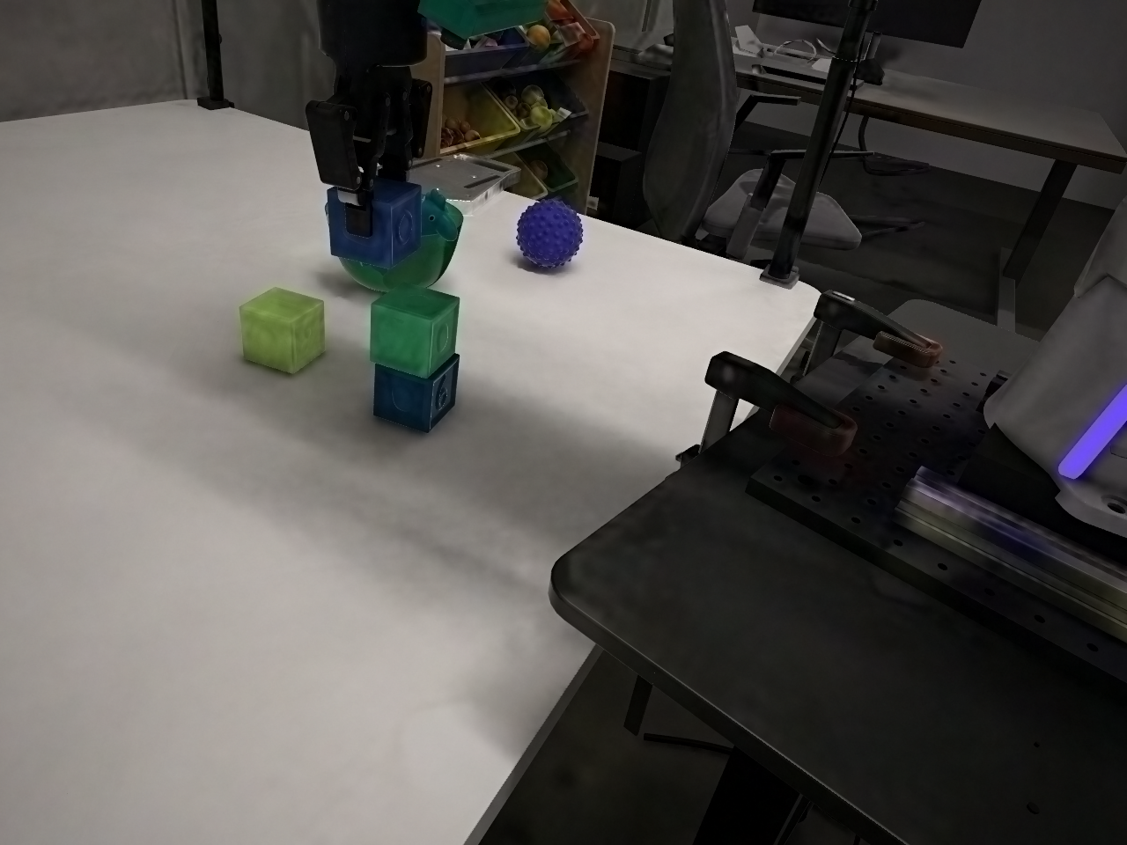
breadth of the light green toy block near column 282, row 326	7.4cm
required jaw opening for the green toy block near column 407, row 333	7.7cm
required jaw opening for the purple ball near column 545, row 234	8.3cm
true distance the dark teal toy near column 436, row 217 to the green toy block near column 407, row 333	23.5cm
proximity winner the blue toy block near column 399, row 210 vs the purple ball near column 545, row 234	the blue toy block
